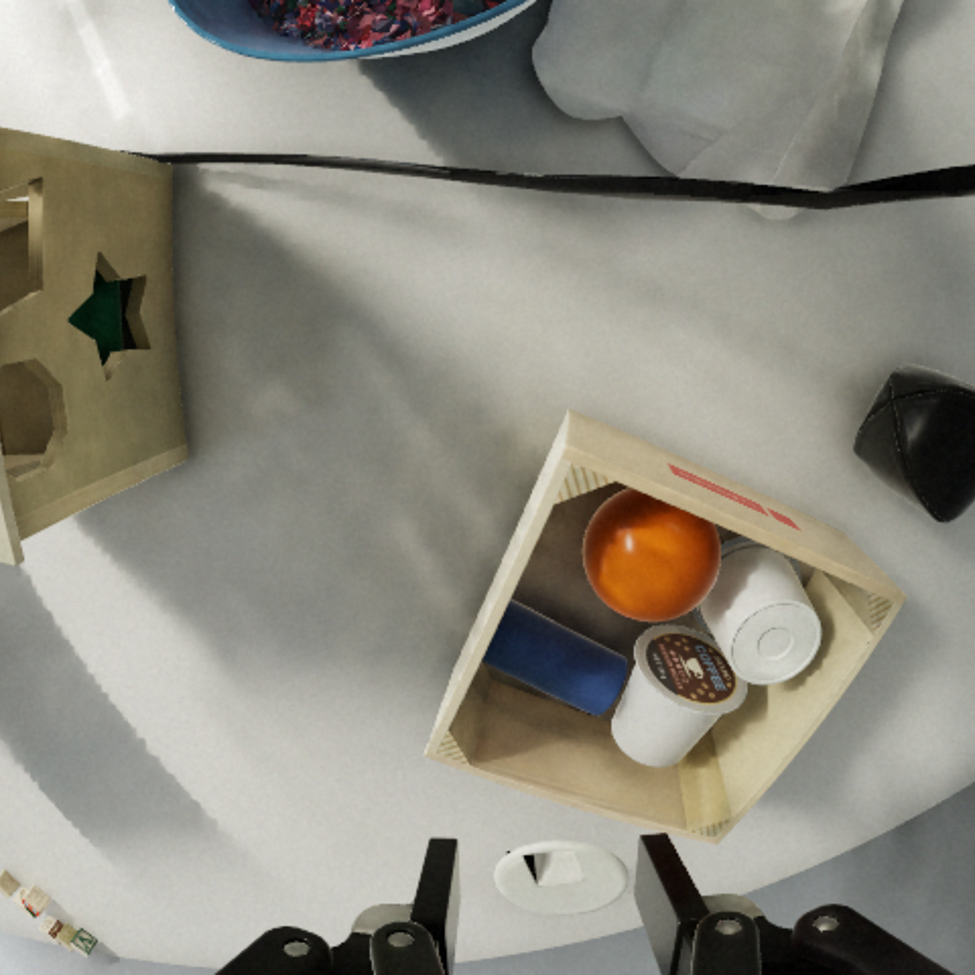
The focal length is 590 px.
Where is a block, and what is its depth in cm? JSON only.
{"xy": [583, 685], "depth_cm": 22.5}
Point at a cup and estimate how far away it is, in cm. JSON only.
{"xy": [699, 679], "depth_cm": 21.4}
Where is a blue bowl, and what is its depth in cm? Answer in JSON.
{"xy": [236, 19], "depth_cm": 15.1}
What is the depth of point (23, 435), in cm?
24.4
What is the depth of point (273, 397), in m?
0.239
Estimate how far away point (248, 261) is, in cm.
22.2
